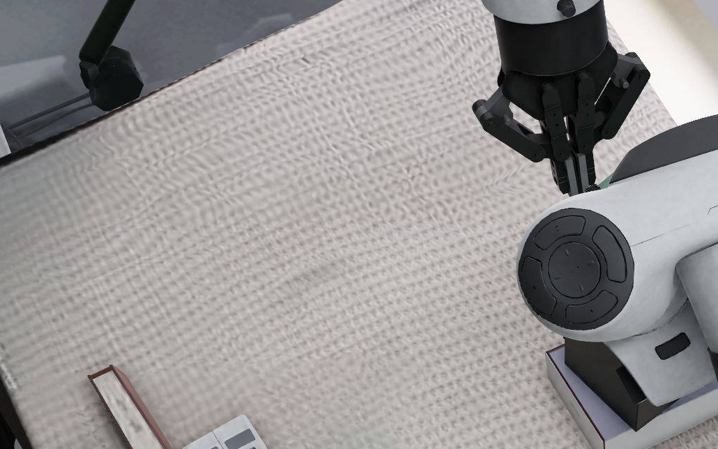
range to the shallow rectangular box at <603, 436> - 6 ft
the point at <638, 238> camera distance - 5 ft
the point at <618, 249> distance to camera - 5 ft
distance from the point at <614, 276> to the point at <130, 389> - 2 ft
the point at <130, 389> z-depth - 7 ft
